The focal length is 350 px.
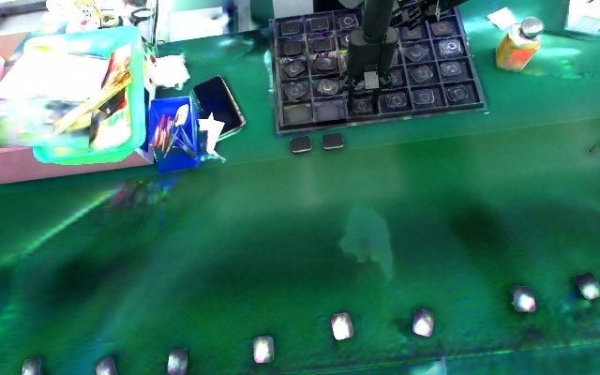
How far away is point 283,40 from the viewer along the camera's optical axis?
91.9 cm

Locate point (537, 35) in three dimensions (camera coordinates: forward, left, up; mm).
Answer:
(749, -503, 322)

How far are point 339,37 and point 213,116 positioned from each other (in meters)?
0.38

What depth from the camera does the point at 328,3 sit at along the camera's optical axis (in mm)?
1183

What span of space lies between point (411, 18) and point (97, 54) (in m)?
0.69

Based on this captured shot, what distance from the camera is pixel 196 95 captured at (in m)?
0.88

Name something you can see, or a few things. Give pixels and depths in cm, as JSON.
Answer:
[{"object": "compartment tray", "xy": [323, 116], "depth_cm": 84.5}, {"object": "black smartphone", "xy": [226, 113], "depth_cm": 86.0}, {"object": "papers", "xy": [67, 80], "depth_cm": 71.3}, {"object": "turquoise basket", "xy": [105, 47], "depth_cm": 75.4}]

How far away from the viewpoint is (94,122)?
702 mm

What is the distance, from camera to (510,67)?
0.83 metres

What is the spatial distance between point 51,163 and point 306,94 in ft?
1.96

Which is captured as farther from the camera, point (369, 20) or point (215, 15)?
point (215, 15)

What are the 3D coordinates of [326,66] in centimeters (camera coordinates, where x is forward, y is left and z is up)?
(87.5, -6.6, 30.0)

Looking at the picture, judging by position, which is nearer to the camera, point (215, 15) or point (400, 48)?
point (400, 48)

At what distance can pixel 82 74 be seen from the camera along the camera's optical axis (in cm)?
72.7

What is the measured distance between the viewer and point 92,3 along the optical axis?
745 millimetres

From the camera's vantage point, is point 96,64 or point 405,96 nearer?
point 96,64

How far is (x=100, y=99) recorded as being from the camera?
684 mm

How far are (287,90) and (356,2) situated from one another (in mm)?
376
